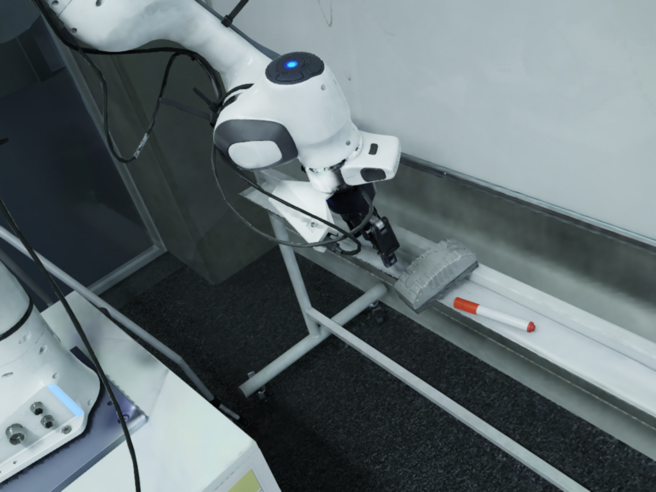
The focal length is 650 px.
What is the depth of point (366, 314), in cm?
207.3
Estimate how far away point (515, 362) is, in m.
1.70
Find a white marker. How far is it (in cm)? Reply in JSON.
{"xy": [505, 318], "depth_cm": 101.1}
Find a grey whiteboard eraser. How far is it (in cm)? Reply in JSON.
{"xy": [425, 277], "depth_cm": 105.8}
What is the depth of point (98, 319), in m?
1.19
